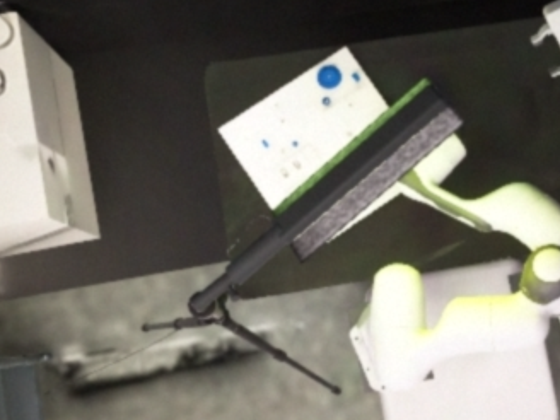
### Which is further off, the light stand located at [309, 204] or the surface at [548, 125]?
The surface at [548, 125]

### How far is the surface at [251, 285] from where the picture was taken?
2.19 meters

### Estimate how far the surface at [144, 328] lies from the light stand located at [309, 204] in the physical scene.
1.43 meters

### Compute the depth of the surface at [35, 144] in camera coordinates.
2.45 meters

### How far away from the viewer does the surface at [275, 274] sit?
2.20 meters

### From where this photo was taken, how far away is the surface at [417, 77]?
2.24 meters

